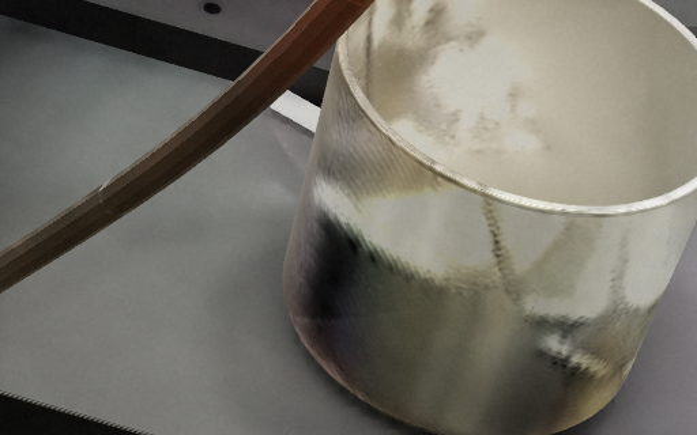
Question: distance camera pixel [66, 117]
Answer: About 56.7 cm.

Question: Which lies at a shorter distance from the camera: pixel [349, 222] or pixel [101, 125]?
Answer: Closer: pixel [349, 222]

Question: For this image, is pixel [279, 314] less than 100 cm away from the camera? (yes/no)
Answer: Yes.

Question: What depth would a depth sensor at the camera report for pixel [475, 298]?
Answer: Looks like 47.4 cm.

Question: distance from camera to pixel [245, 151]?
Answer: It's about 57.2 cm away.

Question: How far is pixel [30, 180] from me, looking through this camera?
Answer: About 54.6 cm from the camera.

